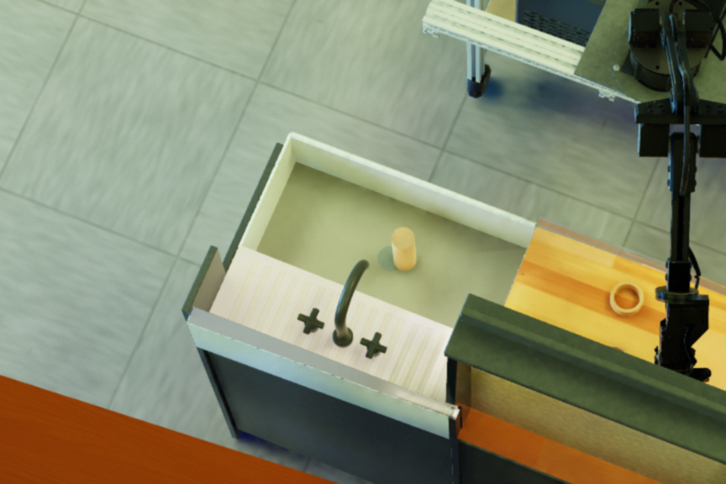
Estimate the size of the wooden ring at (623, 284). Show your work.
True span ≈ 4.2 cm
Edge pixels: (626, 281), (626, 315)
Span in the image = 315 - 281 = 34 px
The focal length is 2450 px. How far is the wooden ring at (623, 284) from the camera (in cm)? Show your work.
Distance = focal length · true span / span in the image = 2450 · 4.2 / 34 = 302.6 cm
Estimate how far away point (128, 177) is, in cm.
371.8
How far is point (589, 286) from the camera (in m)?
3.049
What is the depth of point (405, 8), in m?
3.773
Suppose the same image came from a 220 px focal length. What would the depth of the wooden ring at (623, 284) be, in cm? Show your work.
Distance = focal length · true span / span in the image = 220 · 4.2 / 34 = 27.2 cm
